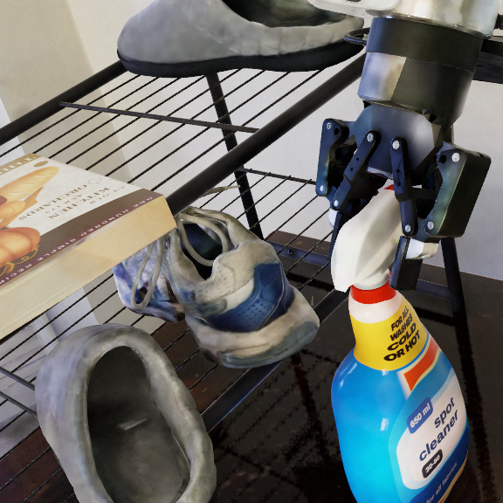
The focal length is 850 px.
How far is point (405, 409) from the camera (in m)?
0.628
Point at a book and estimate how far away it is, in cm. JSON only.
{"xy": [23, 213], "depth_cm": 56.0}
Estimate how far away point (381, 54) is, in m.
0.565
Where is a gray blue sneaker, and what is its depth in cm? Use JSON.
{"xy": [239, 272], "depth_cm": 63.5}
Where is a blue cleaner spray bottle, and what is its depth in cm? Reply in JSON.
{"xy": [407, 428], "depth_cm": 63.2}
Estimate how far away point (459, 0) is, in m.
0.536
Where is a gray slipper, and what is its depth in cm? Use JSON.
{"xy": [133, 415], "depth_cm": 63.7}
